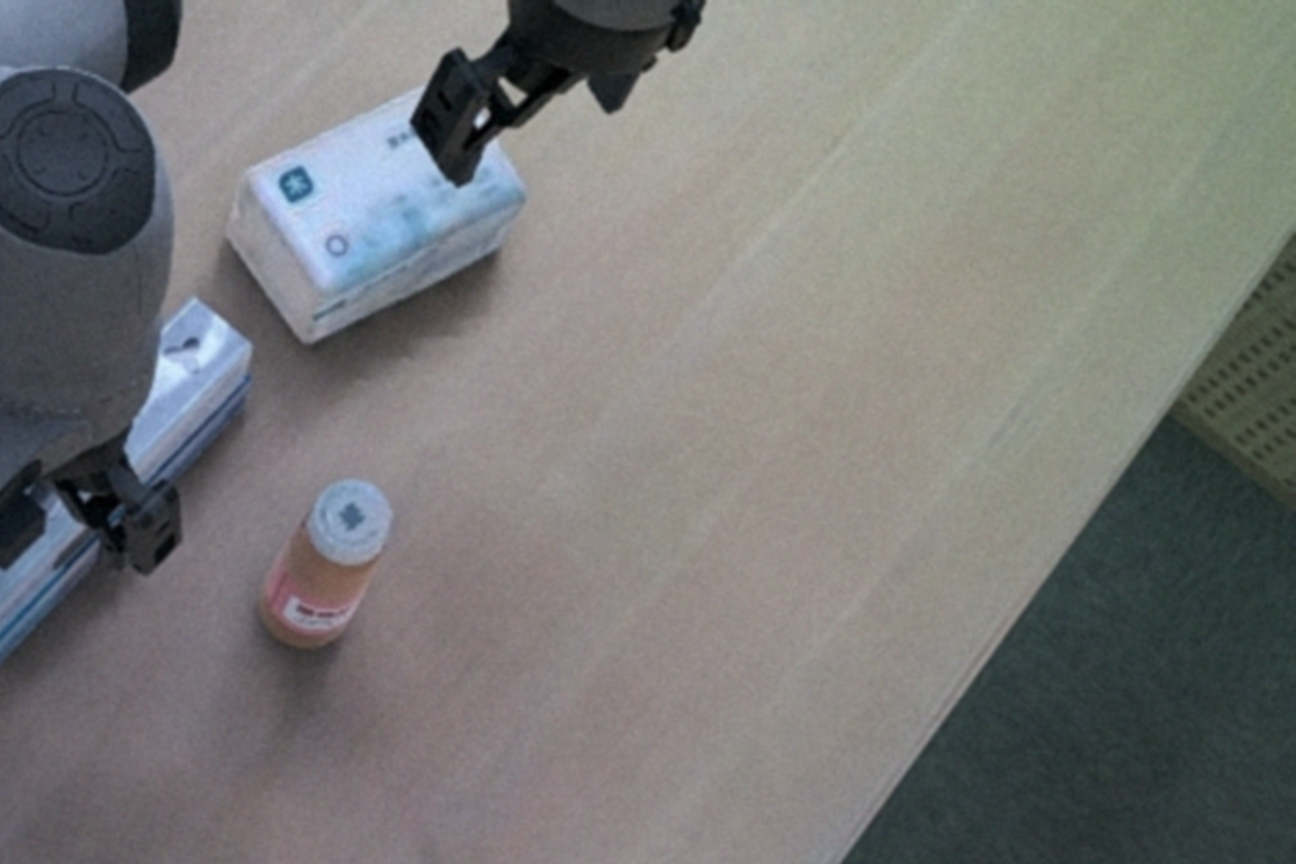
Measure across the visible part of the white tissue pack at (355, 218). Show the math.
Physical span ~ 16.4 cm
Opposite edges: (251, 271), (500, 146)
Span in pixels = sqrt((500 - 251)**2 + (271 - 146)**2) = 279 px
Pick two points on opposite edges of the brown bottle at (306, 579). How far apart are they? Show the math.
Physical span ~ 5.0 cm
Opposite edges: (276, 562), (356, 608)
Span in pixels = sqrt((356 - 276)**2 + (608 - 562)**2) = 92 px
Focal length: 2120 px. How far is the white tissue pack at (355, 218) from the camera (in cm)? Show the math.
Depth = focal length * physical span / span in pixels = 2120 * 16.4 / 279 = 124.6 cm
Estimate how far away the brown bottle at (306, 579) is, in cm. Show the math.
Depth = focal length * physical span / span in pixels = 2120 * 5.0 / 92 = 115.2 cm
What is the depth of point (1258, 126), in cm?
144.2
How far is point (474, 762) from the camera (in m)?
1.191
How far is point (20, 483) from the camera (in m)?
0.879
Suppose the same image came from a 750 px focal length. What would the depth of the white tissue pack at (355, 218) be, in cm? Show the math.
Depth = focal length * physical span / span in pixels = 750 * 16.4 / 279 = 44.1 cm
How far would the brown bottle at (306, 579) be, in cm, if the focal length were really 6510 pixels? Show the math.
Depth = focal length * physical span / span in pixels = 6510 * 5.0 / 92 = 353.8 cm
